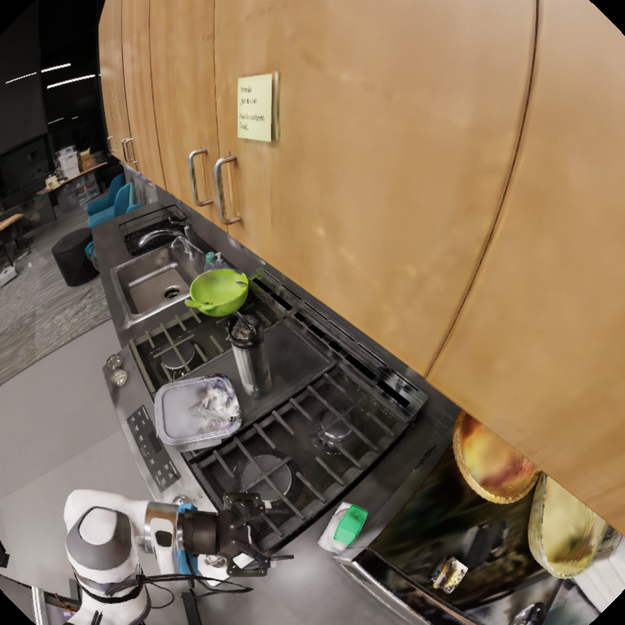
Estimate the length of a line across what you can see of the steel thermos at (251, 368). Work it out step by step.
Real span ≈ 7.4 cm
Opposite edges: (238, 371), (269, 365)
Apparent span = √((269 − 238)² + (371 − 365)²) = 32 px
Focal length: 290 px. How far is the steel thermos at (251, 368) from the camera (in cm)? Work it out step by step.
Depth = focal length × real span / apparent span = 290 × 7.4 / 32 = 67.1 cm
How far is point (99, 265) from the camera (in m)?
1.32
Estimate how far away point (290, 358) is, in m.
0.81
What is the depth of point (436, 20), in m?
0.10
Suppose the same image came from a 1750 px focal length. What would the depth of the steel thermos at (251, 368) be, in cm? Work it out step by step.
Depth = focal length × real span / apparent span = 1750 × 7.4 / 32 = 404.7 cm
